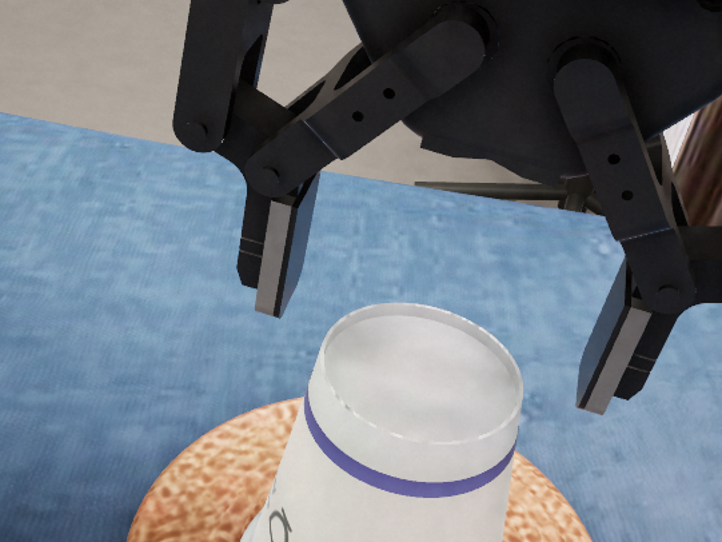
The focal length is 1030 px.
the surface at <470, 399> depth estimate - 26.6 cm
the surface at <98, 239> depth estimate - 44.9 cm
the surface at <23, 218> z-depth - 45.2 cm
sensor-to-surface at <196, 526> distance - 33.2 cm
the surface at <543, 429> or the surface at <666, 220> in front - The surface at <666, 220>
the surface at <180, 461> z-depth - 35.2 cm
